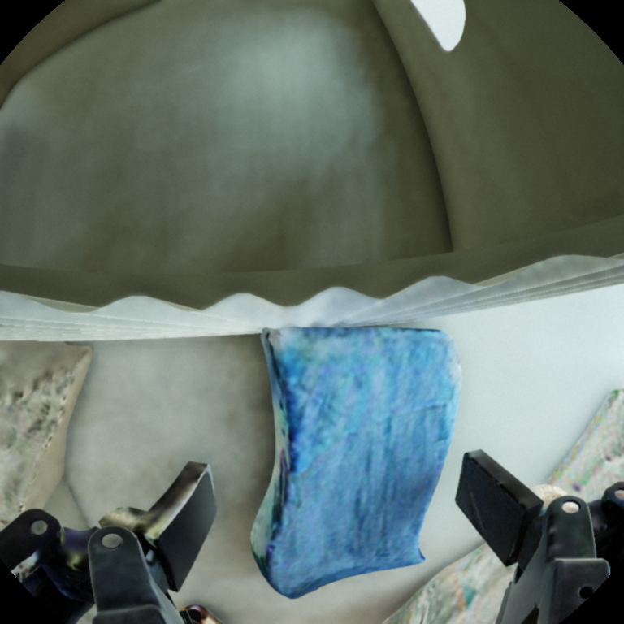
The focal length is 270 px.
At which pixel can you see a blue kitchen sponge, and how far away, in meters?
(353, 470), 0.076 meters

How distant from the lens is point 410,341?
7.8 centimetres

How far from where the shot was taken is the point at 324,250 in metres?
0.095

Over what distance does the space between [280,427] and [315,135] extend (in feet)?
0.355

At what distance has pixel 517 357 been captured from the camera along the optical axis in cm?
9.8

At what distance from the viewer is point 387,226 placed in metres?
0.096

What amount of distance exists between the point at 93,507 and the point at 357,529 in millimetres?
139

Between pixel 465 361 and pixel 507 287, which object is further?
pixel 465 361

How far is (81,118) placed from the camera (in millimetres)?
92

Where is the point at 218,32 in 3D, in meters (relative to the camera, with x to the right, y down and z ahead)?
(-0.057, -0.169, 0.096)

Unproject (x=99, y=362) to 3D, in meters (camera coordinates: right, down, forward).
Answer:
(-0.090, 0.021, 0.090)

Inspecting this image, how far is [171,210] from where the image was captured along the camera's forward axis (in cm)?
9.3

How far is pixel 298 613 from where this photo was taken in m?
0.090

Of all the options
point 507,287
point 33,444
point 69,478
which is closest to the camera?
point 507,287

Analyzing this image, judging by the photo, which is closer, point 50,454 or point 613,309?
point 50,454

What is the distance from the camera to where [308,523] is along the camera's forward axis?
0.067 meters

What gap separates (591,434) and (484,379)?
110 mm

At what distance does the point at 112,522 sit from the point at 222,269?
0.087m
